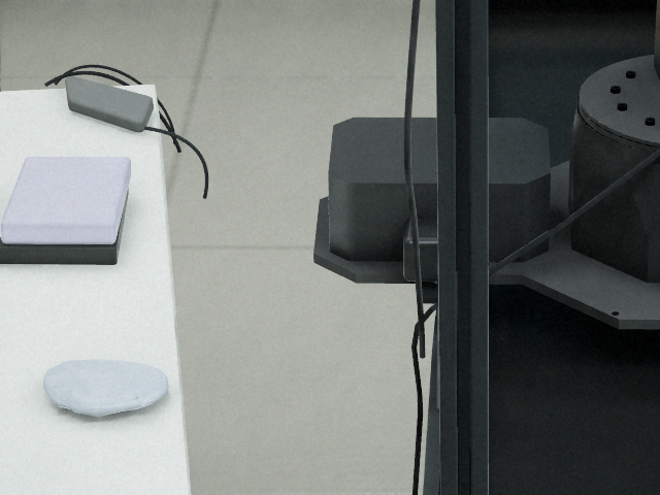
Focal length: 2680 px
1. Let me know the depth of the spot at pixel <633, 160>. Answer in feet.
4 feet.
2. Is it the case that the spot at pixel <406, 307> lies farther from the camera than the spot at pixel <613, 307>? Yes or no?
Yes.
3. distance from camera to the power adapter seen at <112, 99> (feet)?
6 feet.
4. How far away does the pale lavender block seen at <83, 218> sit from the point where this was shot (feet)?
5 feet.
